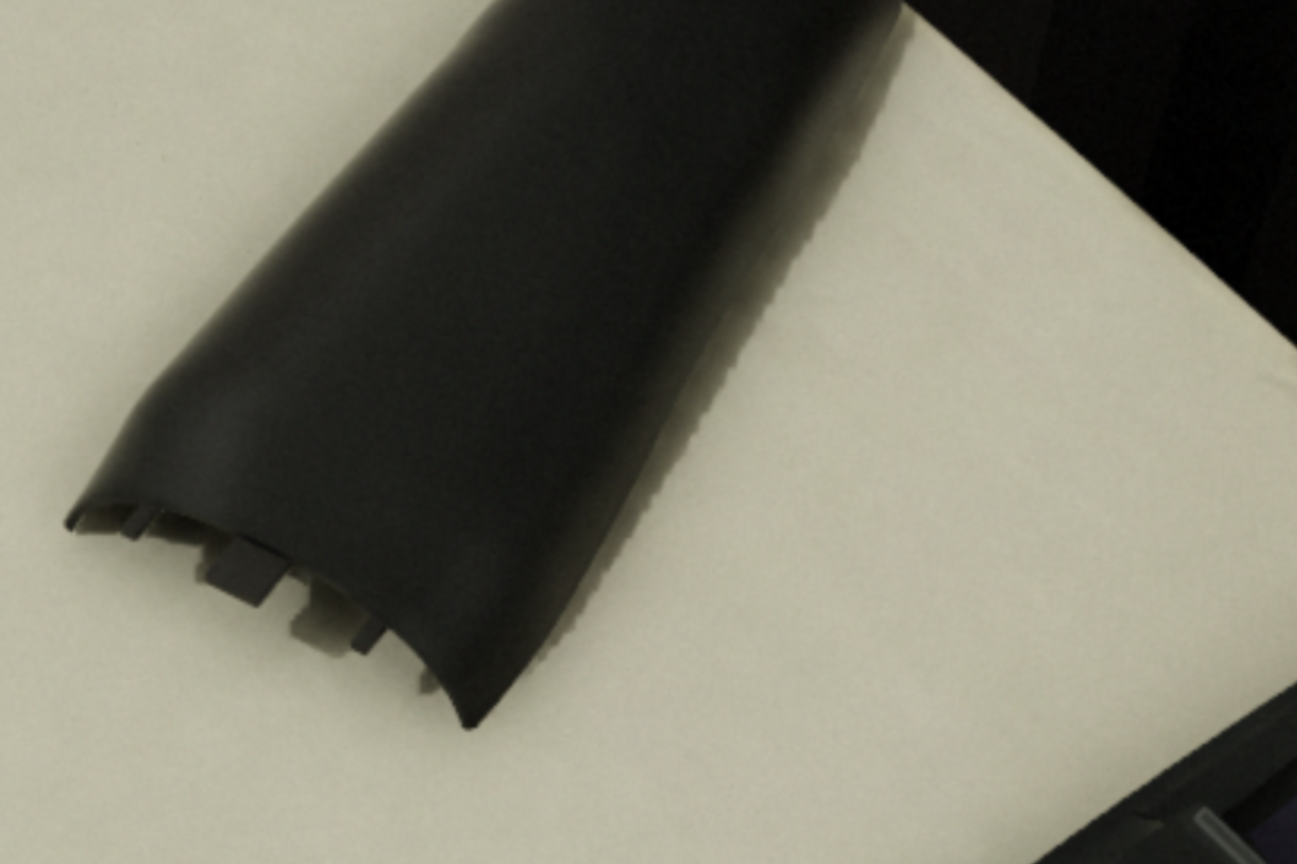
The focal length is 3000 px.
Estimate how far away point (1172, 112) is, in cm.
89.7
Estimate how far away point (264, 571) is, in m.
0.264
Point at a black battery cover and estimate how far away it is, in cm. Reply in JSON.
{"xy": [352, 435], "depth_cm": 26.8}
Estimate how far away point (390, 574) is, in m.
0.264
